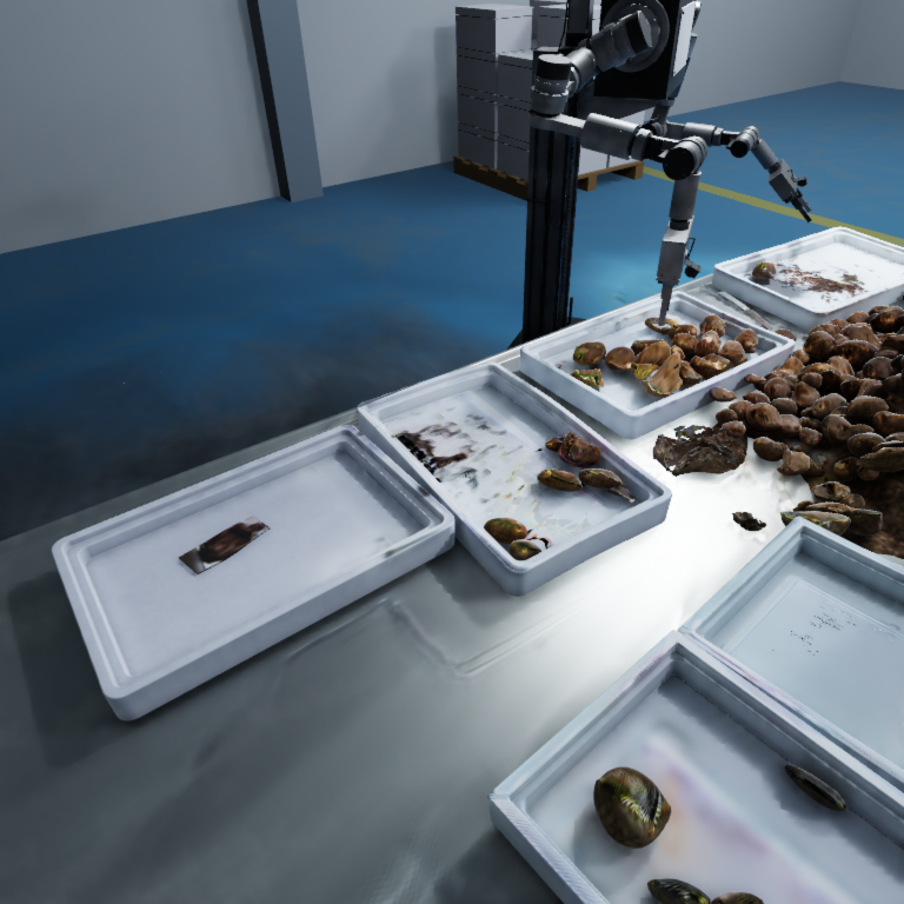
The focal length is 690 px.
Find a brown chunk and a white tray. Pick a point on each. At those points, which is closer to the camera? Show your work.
Brown chunk: pixel (663, 389), depth: about 120.9 cm
White tray: pixel (146, 662), depth: about 80.7 cm
Comparison: 80.7 < 120.9
Closer to the camera: white tray
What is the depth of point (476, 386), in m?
1.280
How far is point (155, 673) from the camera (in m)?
0.757
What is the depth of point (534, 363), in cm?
129.2
